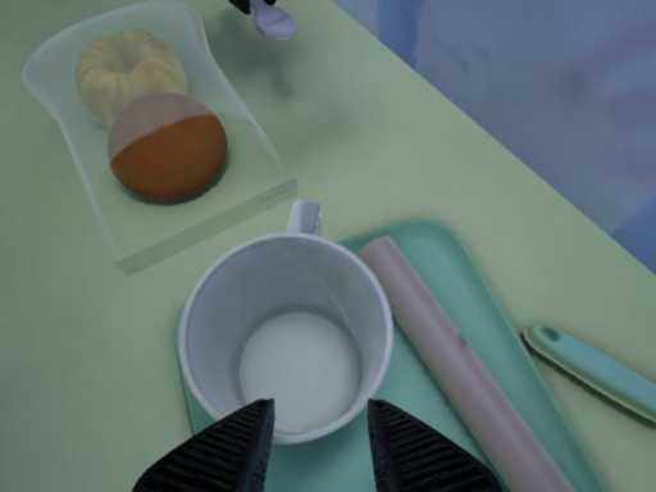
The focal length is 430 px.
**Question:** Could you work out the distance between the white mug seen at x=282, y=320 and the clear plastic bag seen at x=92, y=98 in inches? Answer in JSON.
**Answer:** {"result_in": 8.5}

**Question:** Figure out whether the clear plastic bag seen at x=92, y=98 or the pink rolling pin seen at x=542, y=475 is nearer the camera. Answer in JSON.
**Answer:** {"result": "pink rolling pin"}

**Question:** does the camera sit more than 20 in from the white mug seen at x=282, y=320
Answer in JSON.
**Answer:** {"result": false}

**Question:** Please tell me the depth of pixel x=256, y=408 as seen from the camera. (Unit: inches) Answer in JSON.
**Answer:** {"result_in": 5.6}

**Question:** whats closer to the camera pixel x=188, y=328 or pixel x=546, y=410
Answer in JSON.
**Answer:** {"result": "pixel x=188, y=328"}

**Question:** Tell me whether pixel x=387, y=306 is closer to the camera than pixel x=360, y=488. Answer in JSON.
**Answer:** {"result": true}

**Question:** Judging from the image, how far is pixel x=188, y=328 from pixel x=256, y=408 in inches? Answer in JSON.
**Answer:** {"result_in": 2.9}

